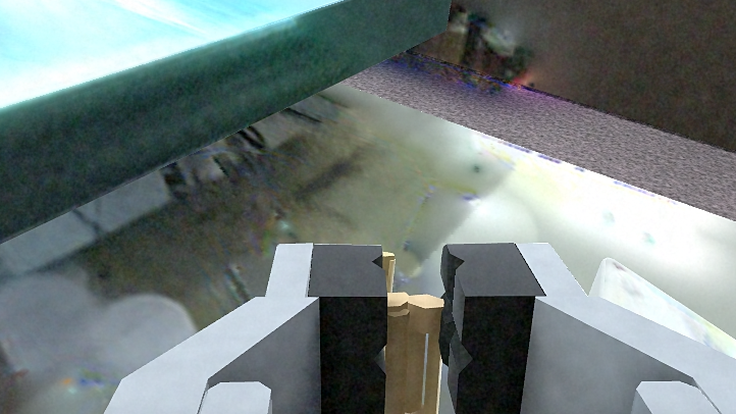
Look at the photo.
forward reach from the gripper tips to pixel <51, 198> = 25.1 cm.
fingertips to pixel <111, 162> along approach axis = 28.4 cm.
lateral move to align with pixel <51, 198> = Left 18.0 cm.
gripper lateral delta to pixel <111, 162> = Left 15.5 cm.
